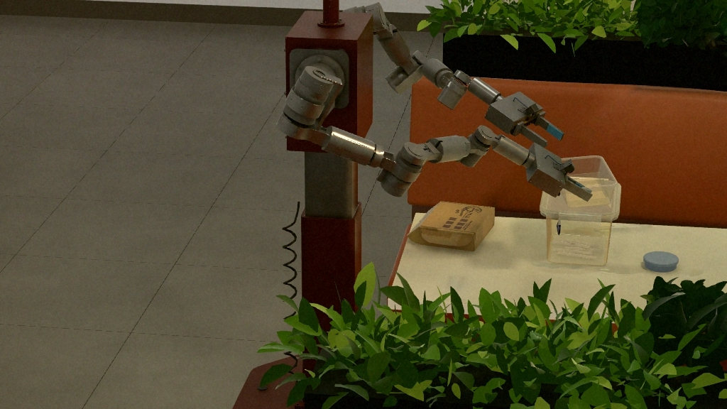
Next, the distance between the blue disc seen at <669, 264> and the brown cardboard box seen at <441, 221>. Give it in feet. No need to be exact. 2
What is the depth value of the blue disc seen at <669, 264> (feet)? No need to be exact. 14
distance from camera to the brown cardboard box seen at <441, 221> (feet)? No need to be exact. 15
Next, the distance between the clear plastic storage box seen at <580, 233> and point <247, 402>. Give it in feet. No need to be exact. 3
